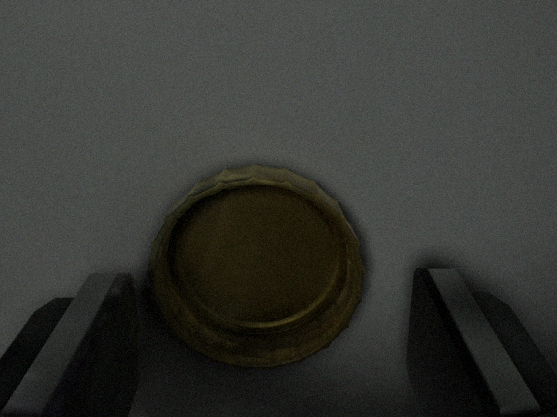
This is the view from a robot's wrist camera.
Q1. dist the point at (47, 327) to the small disc at (276, 244)? In centimeters, please.
A1. 4.7 cm

Q2. The point at (63, 410) or the small disc at (276, 244), farther from camera?
A2. the small disc at (276, 244)

Q3. Looking at this photo, what's the depth of the point at (237, 313)? In centimeters, please.
A3. 12.3 cm

